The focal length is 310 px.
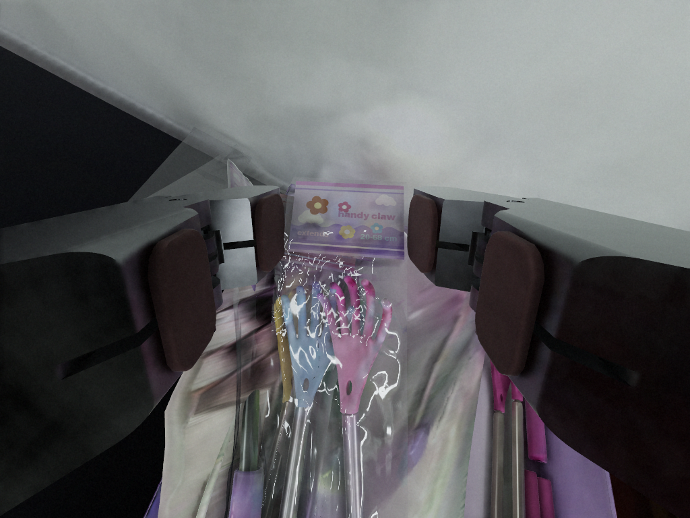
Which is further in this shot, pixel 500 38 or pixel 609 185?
pixel 609 185

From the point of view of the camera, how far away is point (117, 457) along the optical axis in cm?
17.4

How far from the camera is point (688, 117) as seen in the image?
154 mm

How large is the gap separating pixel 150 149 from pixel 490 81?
26.5 cm

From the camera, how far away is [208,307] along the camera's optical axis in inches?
3.07

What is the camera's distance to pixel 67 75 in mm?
299

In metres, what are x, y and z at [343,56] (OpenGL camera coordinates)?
(-0.001, 0.127, -0.192)

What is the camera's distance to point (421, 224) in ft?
0.41

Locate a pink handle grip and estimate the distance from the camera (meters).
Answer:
(531,502), 0.225 meters

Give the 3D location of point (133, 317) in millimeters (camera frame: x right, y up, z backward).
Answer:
(-37, -10, -53)

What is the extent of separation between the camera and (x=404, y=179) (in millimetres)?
250

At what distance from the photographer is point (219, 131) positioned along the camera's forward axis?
28.3 cm

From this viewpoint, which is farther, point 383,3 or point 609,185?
point 609,185

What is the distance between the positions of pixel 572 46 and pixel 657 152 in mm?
80

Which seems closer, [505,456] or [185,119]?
[505,456]

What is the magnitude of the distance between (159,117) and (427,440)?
35.3 cm

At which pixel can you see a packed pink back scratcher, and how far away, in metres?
(362, 429), 0.137 metres

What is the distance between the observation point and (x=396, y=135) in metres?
0.22

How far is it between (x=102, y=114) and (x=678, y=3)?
0.37 metres
